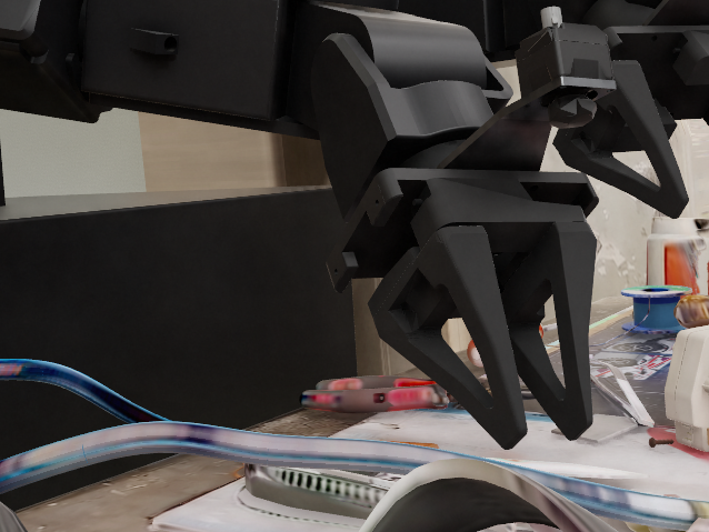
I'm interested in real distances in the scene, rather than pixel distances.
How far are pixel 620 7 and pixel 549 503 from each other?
1.476ft

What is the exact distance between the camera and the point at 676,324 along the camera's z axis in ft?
2.49

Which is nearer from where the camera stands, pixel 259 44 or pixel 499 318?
pixel 499 318

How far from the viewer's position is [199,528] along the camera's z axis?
16.97 inches

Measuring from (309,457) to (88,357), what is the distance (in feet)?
1.35

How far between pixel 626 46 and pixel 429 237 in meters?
0.21

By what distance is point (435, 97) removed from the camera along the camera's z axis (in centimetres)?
42.6

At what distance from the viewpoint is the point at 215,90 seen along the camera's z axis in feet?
1.69

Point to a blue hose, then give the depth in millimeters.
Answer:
[115, 442], 351 millimeters

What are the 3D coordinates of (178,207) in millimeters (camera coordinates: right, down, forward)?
(-131, -44, 786)

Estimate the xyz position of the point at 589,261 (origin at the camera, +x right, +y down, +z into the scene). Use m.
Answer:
(0.092, -0.002, 0.405)

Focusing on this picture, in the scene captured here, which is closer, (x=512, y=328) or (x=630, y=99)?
(x=512, y=328)

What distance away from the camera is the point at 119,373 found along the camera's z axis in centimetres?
74.6

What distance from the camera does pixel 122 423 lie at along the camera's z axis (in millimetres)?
750

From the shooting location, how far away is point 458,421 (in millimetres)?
566

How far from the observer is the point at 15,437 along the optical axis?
681mm

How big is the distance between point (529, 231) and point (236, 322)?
0.47 meters

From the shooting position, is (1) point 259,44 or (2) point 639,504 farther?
(1) point 259,44
